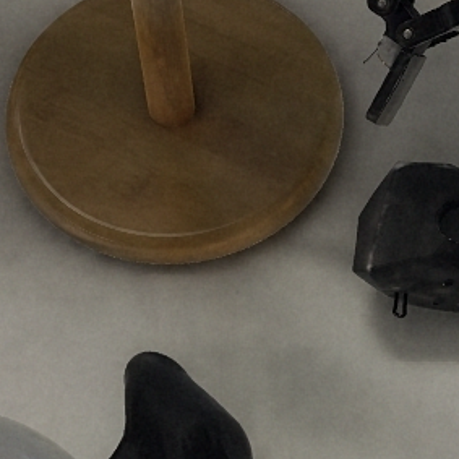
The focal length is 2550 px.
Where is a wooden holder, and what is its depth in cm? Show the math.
Location: (135, 167)
Edges: (10, 92), (341, 92)
Span in pixels = 341 - 10 = 331 px
Physical span ≈ 16.3 cm
Distance from the camera = focal length · physical span / span in pixels = 2550 · 16.3 / 331 = 125.6 cm
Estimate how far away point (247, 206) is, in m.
1.222
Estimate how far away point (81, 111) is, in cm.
124.8
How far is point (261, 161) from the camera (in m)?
1.234
